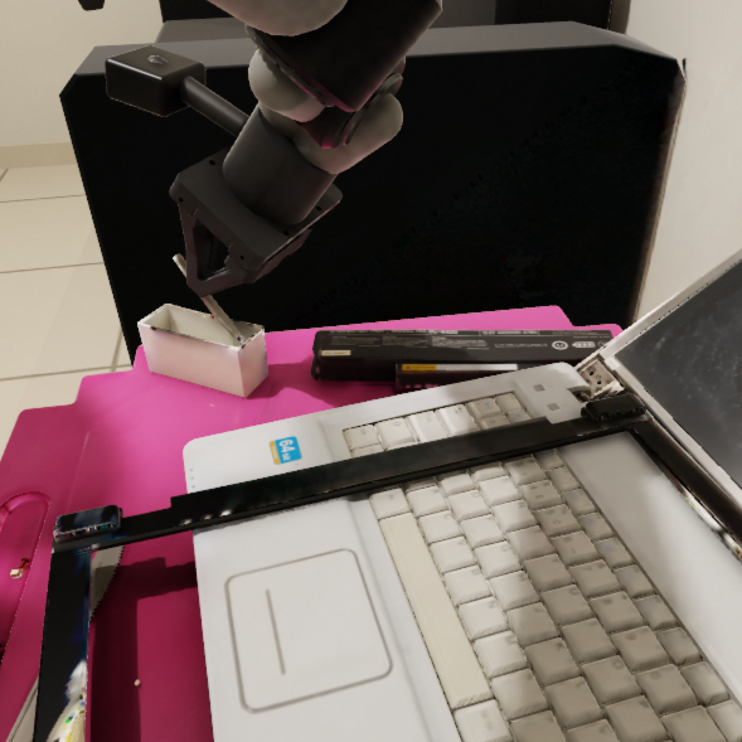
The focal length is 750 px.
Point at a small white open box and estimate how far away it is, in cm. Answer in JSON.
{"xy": [188, 359], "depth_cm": 52.9}
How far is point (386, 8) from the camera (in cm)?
27.2
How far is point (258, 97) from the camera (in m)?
0.30
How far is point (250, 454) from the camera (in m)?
0.43
